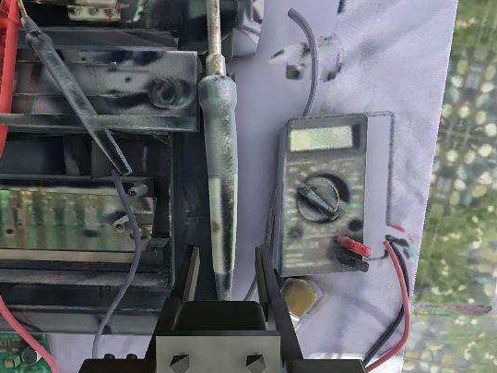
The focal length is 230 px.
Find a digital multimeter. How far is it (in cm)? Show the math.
Pixel: (304, 246)
Edge pixels: (317, 115), (322, 274)
Size in pixels = sqrt((322 - 317)**2 + (274 - 115)**2) = 159 px
True size ~ 13.2 cm
Distance from the camera = focal length * true size / size in pixels = 230 * 13.2 / 159 = 19.1 cm
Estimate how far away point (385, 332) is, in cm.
23.1
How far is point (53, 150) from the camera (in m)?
0.20
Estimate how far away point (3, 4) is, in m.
0.13
